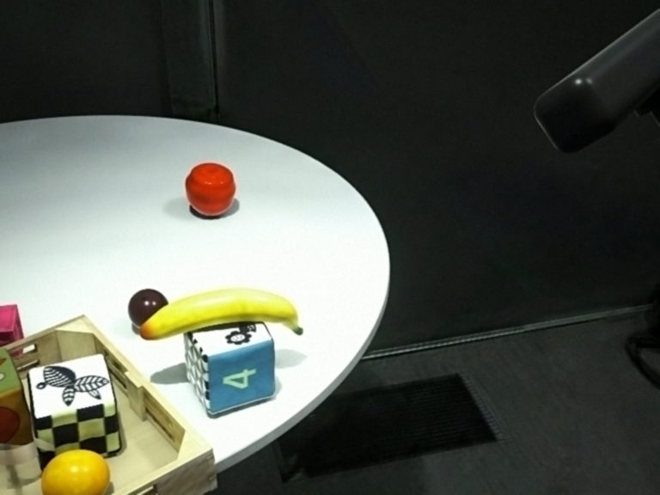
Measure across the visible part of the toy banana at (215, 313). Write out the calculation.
True size ≈ 15.7 cm
Edge pixels: (153, 315), (296, 311)
Size in the image = sqrt((296 - 153)^2 + (315 - 311)^2) = 143 px
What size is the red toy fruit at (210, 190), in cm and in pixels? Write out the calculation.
True size ≈ 7.9 cm
Edge pixels: (210, 163), (210, 215)
Size in the image = 215 - 163 = 52 px
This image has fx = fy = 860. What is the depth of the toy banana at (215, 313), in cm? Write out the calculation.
Distance from the camera = focal length * true size / size in the image = 860 * 15.7 / 143 = 94.4 cm
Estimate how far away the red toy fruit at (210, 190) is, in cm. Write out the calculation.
Distance from the camera = focal length * true size / size in the image = 860 * 7.9 / 52 = 130.7 cm
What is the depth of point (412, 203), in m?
1.98
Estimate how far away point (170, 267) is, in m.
1.20
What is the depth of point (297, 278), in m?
1.18
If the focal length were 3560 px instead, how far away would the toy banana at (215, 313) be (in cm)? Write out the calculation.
Distance from the camera = focal length * true size / size in the image = 3560 * 15.7 / 143 = 390.9 cm
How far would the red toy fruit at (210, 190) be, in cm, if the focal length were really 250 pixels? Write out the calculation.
Distance from the camera = focal length * true size / size in the image = 250 * 7.9 / 52 = 38.0 cm
